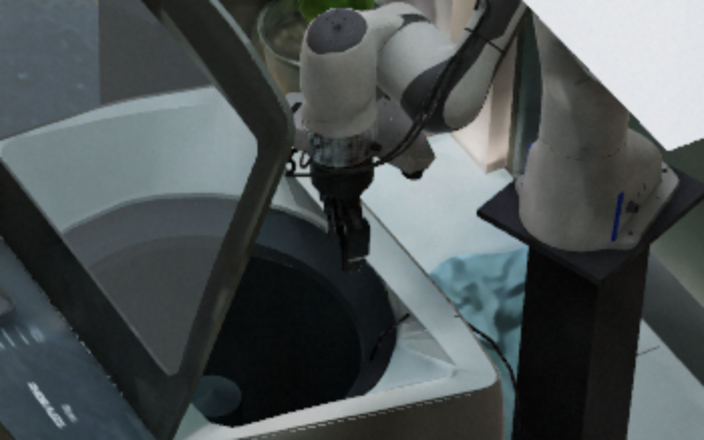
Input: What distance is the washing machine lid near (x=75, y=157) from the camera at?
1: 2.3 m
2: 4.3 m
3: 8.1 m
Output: 2
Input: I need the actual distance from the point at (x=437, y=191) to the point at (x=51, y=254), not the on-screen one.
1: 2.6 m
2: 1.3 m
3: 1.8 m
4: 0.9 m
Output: 3
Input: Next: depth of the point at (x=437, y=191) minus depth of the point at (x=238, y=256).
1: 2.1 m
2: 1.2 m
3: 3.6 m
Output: 1
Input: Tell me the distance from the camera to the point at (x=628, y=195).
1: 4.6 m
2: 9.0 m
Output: 1
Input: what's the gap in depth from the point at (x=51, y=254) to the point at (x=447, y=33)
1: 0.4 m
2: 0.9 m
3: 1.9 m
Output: 3
